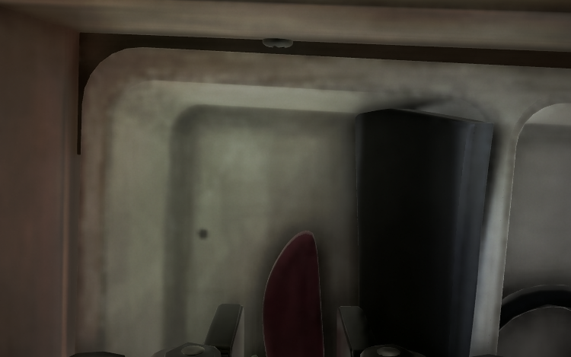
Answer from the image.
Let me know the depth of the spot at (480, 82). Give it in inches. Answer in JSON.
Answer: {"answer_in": 5.4}
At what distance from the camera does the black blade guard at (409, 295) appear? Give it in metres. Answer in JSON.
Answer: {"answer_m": 0.160}
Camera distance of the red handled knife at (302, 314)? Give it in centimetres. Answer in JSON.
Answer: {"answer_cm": 18.0}
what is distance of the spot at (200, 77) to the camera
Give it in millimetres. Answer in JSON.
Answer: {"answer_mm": 143}
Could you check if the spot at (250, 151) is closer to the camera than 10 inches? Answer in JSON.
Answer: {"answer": true}
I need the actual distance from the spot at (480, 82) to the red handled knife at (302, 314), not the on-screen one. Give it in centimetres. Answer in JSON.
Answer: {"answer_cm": 8.3}
